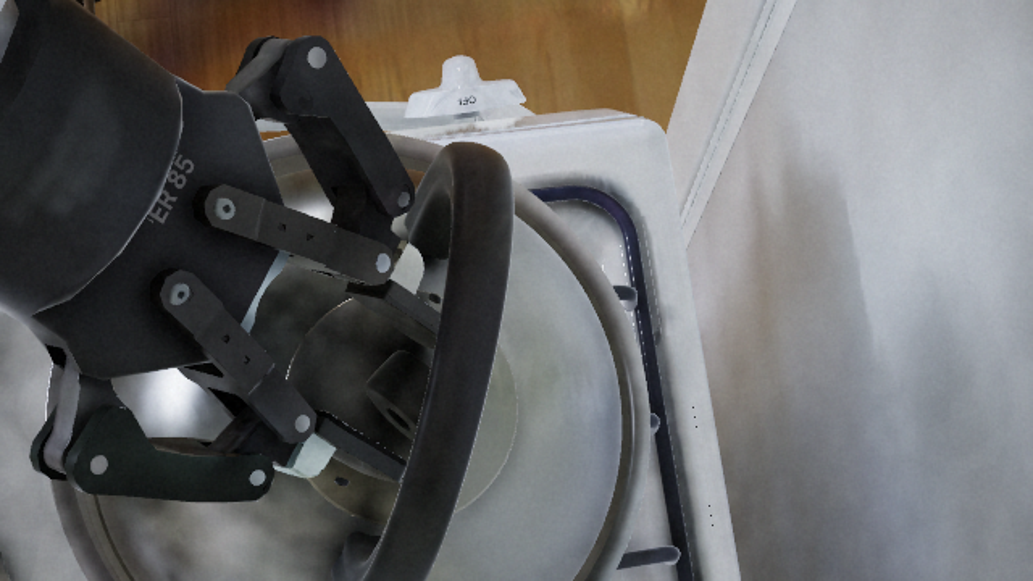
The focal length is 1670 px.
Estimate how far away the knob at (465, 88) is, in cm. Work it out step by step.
Real span ≈ 3.0 cm
Opposite edges: (465, 56), (465, 117)
Span in pixels = 117 - 56 = 61 px
Depth = focal length × real span / span in pixels = 1670 × 3.0 / 61 = 82.1 cm
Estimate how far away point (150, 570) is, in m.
0.549
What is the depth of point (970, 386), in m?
0.649
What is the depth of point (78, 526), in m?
0.568
